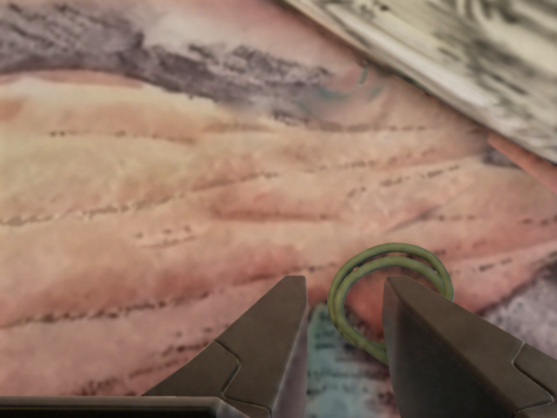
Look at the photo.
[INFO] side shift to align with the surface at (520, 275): right by 0.040 metres
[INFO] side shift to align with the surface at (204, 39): left by 0.032 metres
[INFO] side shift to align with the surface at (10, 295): left by 0.072 metres
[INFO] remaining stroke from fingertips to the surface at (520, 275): 0.016 metres
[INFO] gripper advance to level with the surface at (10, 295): 0.013 metres
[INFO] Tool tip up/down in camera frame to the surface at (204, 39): up
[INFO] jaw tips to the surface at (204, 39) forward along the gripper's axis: 0.049 metres
